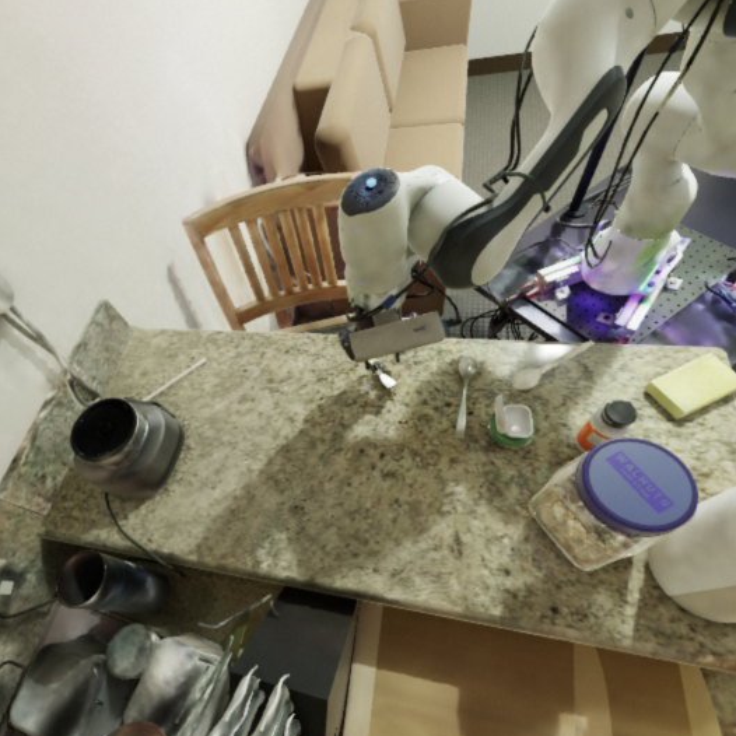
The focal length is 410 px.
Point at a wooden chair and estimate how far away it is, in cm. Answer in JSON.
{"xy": [315, 291], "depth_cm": 128.2}
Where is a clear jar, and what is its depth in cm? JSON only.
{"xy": [591, 533], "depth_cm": 50.6}
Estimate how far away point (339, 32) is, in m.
1.829
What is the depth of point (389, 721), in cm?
62.6
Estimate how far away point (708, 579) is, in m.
0.475
